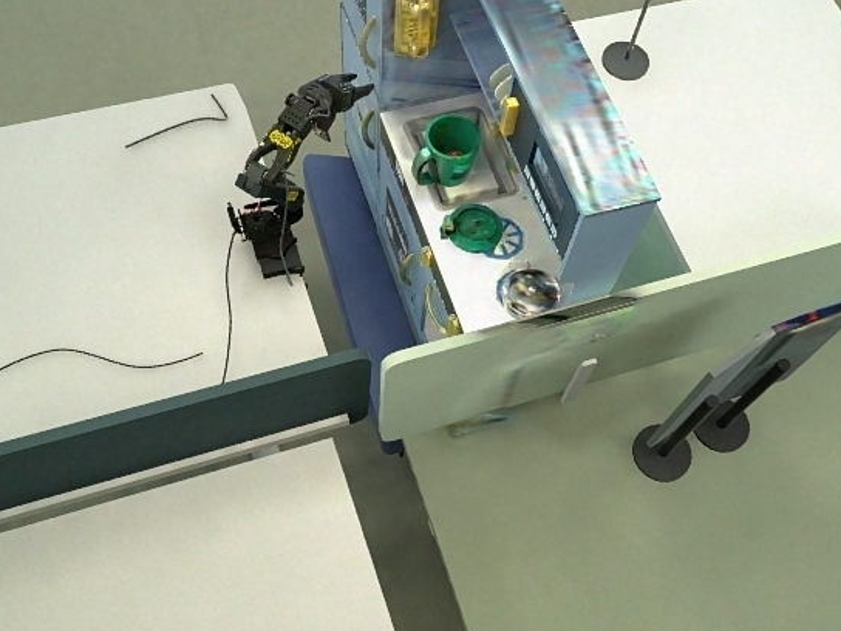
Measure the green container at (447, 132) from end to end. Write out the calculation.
Real size ≈ 12.6 cm
Endpoints: (435, 182), (463, 116)
Size in pixels = √((463 − 435)² + (182 − 116)²) = 72 px
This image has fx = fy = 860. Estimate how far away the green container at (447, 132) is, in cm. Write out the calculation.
Distance from the camera = focal length × real size ÷ size in pixels = 860 × 12.6 ÷ 72 = 150.5 cm
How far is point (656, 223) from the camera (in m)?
2.710
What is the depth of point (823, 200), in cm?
202.9
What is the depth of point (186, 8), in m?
2.897
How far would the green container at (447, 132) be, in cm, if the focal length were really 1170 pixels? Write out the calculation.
Distance from the camera = focal length × real size ÷ size in pixels = 1170 × 12.6 ÷ 72 = 204.8 cm
